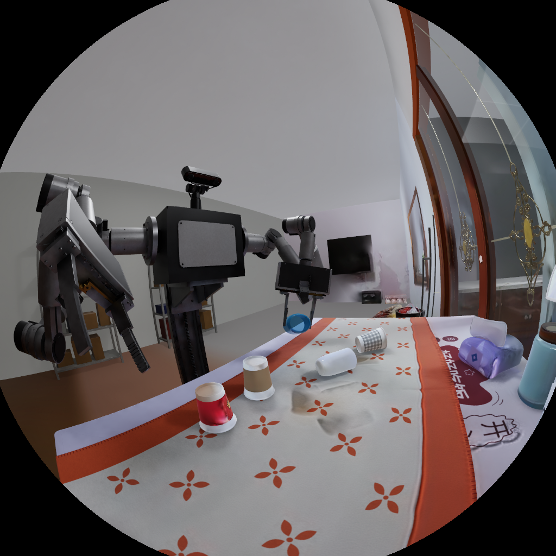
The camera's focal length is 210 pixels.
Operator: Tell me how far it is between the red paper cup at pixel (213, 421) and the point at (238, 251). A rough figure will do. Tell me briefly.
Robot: About 22 inches.
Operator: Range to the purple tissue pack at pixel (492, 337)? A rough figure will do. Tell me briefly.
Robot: 11 inches from the camera.
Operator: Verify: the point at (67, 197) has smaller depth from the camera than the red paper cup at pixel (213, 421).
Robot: yep
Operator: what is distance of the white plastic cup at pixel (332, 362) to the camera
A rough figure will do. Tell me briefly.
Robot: 18 inches.
